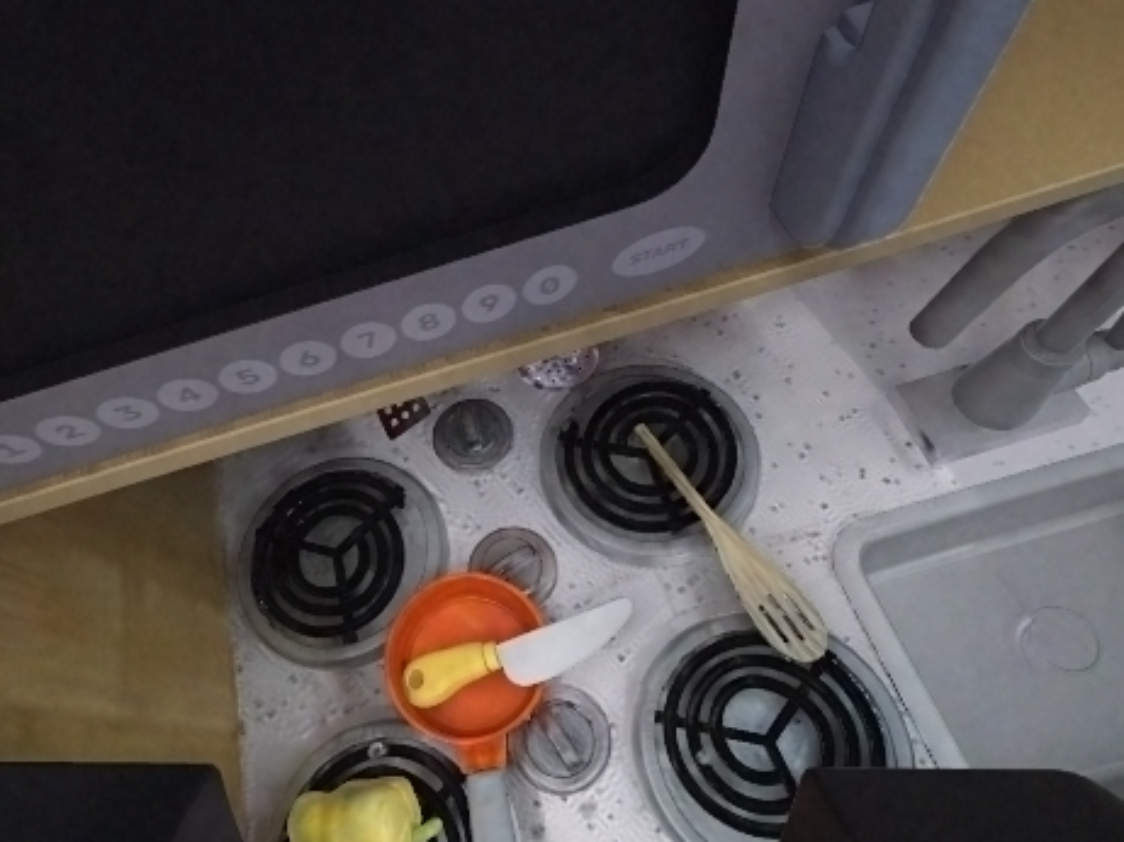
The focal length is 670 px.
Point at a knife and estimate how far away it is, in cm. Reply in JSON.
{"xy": [436, 675], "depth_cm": 35.3}
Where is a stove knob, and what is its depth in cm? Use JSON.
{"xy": [553, 750], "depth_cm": 34.8}
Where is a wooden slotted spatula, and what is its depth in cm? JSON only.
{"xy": [755, 573], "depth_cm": 36.2}
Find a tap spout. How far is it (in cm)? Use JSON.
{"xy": [969, 293], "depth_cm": 27.2}
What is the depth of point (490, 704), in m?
0.36
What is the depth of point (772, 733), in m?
0.34
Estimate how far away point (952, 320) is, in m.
0.28
